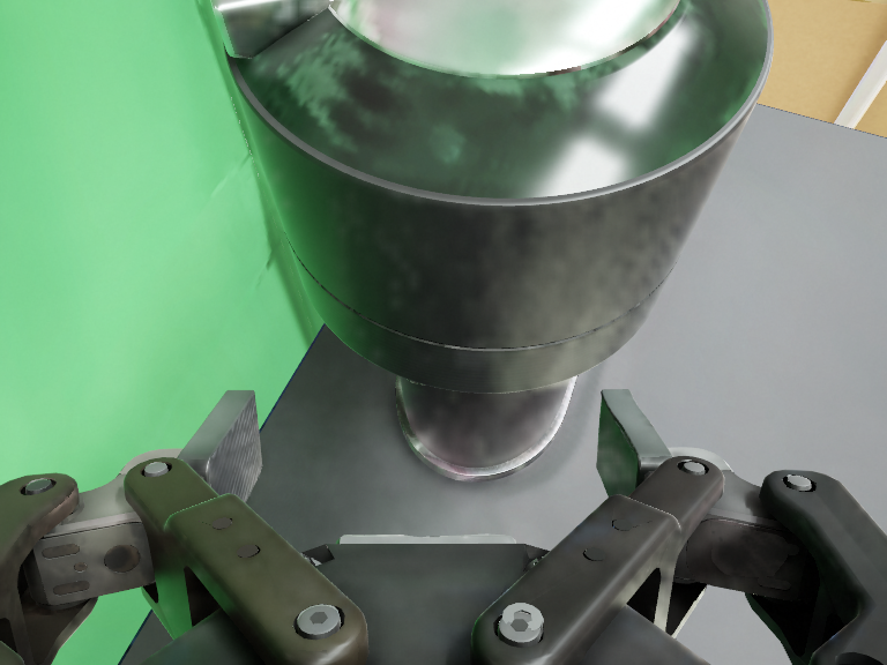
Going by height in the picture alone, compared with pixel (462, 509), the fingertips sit higher.
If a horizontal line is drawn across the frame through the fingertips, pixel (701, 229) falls above it.
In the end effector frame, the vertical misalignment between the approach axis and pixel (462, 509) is 15.1 cm down.
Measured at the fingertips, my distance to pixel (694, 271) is 35.9 cm.
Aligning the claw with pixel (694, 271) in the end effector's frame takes 18.7 cm right and 3.5 cm down.
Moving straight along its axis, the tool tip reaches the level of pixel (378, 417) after 22.2 cm.
